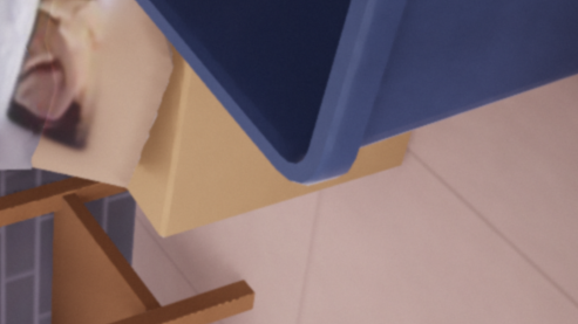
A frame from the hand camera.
Question: depth from camera for the surface at (541, 47)
Answer: It's about 1138mm away.

Question: Depth of the surface at (182, 48) from the viewer?
Answer: Around 1181mm.

Question: How far does the surface at (306, 160) lie from the point of view of this shot?
Answer: 1061mm from the camera.

Question: Can you measure the surface at (355, 109) to the surface at (541, 47)?
Answer: roughly 202mm

Question: Depth estimate for the surface at (266, 95), please.
Answer: Around 1135mm.

Question: camera to the surface at (387, 38) distance pls
Answer: Around 981mm.

Question: What's the distance from my viewpoint to the surface at (544, 20)?
Answer: The depth is 1114mm.

Question: At what distance from the camera does the surface at (355, 109) appear?
Answer: Roughly 1018mm from the viewpoint.

